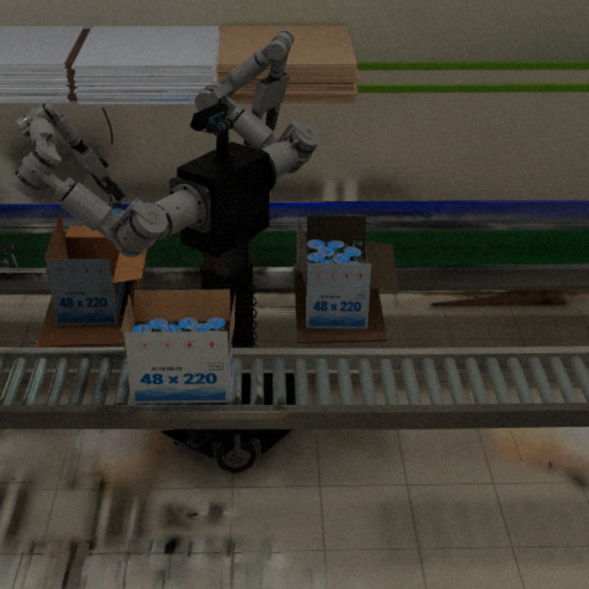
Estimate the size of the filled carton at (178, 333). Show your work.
True size ~ 36.6 cm
Edges: (178, 289), (178, 402)
Size in pixels = 402 - 289 = 113 px
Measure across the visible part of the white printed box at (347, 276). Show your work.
True size ~ 42.4 cm
Edges: (347, 215), (347, 328)
Size in pixels = 328 - 215 = 113 px
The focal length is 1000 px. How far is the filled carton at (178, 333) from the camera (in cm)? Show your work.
Depth = focal length * true size / size in pixels = 1000 * 36.6 / 113 = 323.9 cm
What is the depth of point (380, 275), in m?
3.46
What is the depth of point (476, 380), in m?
3.28
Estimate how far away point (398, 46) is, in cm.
437.7
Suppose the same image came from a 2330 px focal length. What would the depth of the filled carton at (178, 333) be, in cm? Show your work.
Depth = focal length * true size / size in pixels = 2330 * 36.6 / 113 = 754.7 cm
